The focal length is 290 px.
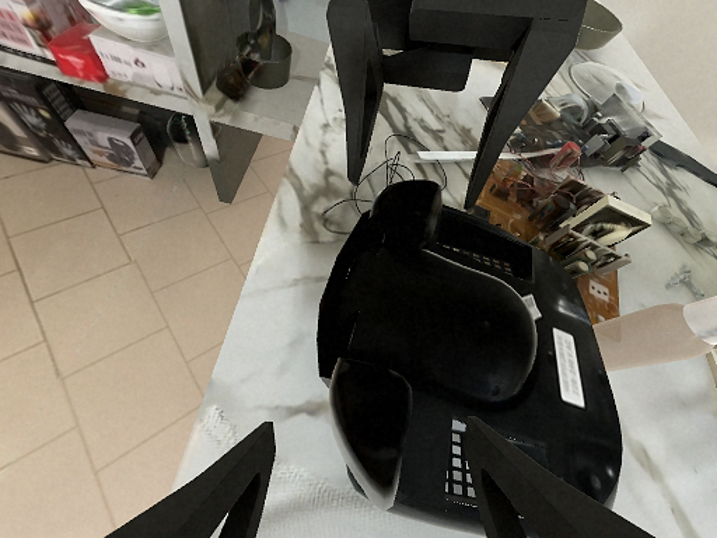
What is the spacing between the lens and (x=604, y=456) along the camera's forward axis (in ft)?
0.497

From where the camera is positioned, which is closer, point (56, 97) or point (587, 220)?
point (587, 220)

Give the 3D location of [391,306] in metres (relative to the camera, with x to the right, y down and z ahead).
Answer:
(0.016, 0.018, 0.141)

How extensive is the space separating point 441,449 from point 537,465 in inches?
2.66

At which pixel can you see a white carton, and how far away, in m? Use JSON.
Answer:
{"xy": [147, 60], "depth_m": 0.883}

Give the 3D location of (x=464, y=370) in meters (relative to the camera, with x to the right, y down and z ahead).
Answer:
(0.051, 0.049, 0.141)

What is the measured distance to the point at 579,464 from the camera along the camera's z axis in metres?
0.145

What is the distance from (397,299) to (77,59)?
130.2 cm

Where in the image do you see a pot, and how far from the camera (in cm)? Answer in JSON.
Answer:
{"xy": [245, 49], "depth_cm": 107.5}

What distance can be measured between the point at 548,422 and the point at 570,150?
0.991ft

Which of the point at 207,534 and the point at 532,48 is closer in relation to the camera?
the point at 207,534

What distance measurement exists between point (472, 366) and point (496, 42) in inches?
6.08

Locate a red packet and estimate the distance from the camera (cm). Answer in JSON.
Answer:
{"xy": [65, 49], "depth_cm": 85.9}

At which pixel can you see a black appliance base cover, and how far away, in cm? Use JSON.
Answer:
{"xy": [394, 345], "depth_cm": 13.5}

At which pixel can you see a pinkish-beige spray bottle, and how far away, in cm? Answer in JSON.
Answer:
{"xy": [639, 346], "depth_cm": 17.1}

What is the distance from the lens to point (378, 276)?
145 millimetres

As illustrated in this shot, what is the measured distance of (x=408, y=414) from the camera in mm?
109

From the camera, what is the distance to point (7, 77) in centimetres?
102.1

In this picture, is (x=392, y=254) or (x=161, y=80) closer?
(x=392, y=254)

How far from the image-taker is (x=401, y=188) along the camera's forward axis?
6.34 inches

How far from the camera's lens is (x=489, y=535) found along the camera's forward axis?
8.2cm

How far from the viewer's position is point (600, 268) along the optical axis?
271mm

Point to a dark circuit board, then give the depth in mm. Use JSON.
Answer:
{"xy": [565, 128], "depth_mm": 392}
